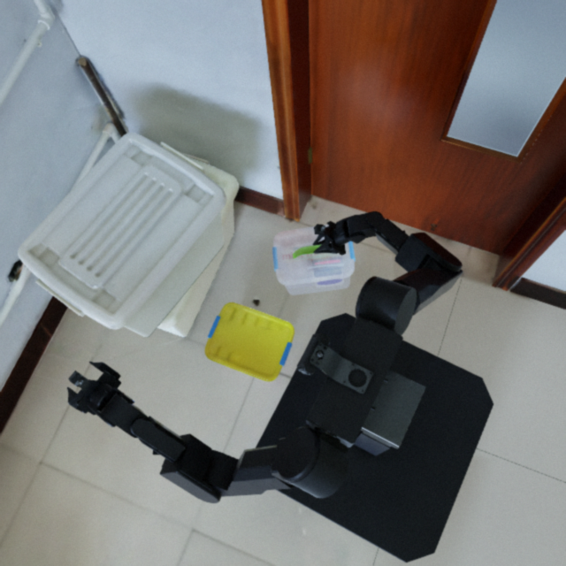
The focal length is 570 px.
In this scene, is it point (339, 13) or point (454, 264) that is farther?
point (454, 264)

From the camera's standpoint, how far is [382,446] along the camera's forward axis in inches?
57.52

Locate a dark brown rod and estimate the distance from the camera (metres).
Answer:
(110, 108), 1.992 metres

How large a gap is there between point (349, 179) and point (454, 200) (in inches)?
15.21

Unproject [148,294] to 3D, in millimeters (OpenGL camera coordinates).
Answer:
(-357, -29, -1503)

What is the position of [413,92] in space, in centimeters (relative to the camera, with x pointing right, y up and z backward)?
(35.9, 52.5, -156.3)

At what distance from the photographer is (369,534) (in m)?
1.678

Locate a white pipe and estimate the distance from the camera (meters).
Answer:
(26,50), 1.530 meters

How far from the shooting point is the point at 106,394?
1349 millimetres

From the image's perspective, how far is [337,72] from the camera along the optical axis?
1609 millimetres

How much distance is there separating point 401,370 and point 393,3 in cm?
107.5

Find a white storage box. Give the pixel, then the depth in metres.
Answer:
(153, 309), 1.664 metres

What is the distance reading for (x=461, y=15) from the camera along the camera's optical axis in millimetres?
1280

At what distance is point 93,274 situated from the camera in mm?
1521

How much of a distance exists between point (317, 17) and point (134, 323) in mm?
953

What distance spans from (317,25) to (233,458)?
3.753 ft

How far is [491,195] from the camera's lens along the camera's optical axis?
6.103 feet

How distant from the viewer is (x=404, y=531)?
1676mm

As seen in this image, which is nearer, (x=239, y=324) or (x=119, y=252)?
(x=119, y=252)

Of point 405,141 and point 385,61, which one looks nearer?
point 385,61
